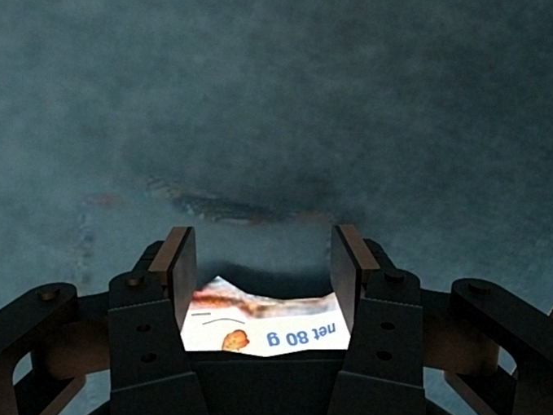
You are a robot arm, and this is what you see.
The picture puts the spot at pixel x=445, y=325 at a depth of 10.6 cm.
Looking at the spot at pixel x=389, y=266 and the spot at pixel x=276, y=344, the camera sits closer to the spot at pixel x=389, y=266.
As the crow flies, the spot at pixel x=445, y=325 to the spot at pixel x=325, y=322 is 9.4 cm.
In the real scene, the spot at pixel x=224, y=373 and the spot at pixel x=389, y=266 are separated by 6.6 cm, point to point.
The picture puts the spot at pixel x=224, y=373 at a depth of 8.0 cm.
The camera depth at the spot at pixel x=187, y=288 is 14.0 cm.
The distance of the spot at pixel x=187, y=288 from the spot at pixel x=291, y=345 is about 7.4 cm.
